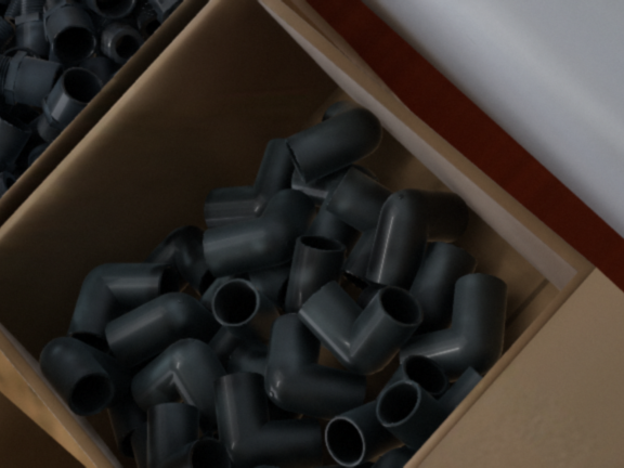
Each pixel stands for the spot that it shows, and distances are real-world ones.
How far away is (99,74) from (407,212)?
0.913ft

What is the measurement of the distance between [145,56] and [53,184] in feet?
0.261

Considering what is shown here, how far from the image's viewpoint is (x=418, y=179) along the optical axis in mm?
1660

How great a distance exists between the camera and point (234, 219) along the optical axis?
1690 millimetres

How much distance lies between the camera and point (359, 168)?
5.438 ft

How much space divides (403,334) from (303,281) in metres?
0.079

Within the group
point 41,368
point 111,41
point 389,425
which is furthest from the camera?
point 111,41

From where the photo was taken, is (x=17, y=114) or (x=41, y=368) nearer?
(x=41, y=368)

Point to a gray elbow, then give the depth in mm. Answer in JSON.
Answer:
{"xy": [406, 251], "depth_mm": 1591}

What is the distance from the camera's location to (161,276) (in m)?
1.691

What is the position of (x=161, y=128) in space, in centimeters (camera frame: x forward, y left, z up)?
(168.2, 7.6, 5.4)

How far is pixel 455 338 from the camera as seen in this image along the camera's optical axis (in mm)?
1558

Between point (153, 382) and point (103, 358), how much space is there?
0.112 ft

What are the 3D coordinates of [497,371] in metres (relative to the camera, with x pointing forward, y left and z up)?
(1.428, -0.080, -0.059)

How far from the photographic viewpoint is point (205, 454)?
1592 millimetres

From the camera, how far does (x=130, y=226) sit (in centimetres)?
170.2

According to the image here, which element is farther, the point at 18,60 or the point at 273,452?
the point at 18,60

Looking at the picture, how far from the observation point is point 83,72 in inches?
69.98
